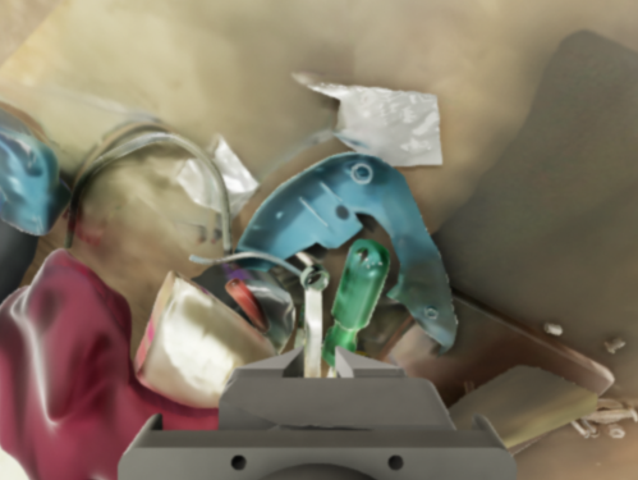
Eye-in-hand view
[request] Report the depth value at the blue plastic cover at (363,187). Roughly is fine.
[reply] Maybe 20 centimetres.
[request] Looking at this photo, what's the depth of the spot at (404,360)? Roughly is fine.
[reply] It's roughly 26 centimetres from the lens.
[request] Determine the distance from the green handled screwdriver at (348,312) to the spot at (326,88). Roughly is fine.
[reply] Around 14 centimetres.
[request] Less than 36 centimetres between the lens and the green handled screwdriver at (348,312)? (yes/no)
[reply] Yes
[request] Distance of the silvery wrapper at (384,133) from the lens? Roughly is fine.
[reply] It's roughly 18 centimetres from the lens.
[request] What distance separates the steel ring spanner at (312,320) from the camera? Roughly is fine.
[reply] 23 centimetres, roughly.
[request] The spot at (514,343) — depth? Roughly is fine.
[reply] Depth: 23 centimetres.
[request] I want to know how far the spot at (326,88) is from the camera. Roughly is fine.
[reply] About 17 centimetres from the camera.
